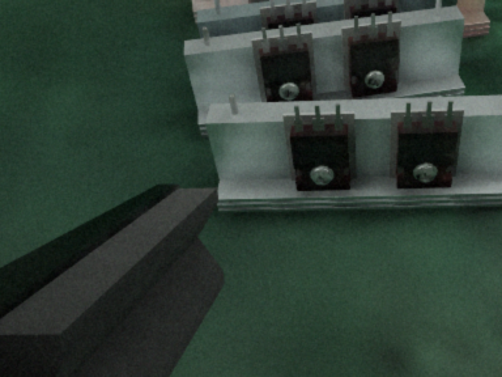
Query: The silver heat sink bar at 315,138 - up or down from the tool axis in the wrist image?
Result: Up
Query: Sideways and up-down adjustment to point the claw at the surface at 335,17?
Result: Left by 0 in; up by 2 in
Query: How much space is there between your fingertips and the surface at 421,37?
Result: 4 in
Query: How far to go forward till I'm level with the silver heat sink bar at 315,138?
Result: 2 in
Query: How much farther forward along the tool axis is the surface at 335,17 than the fingertips?
Result: 4 in
Query: Up or down, going by the wrist camera, to point the end effector at the surface at 302,306?
Result: Down
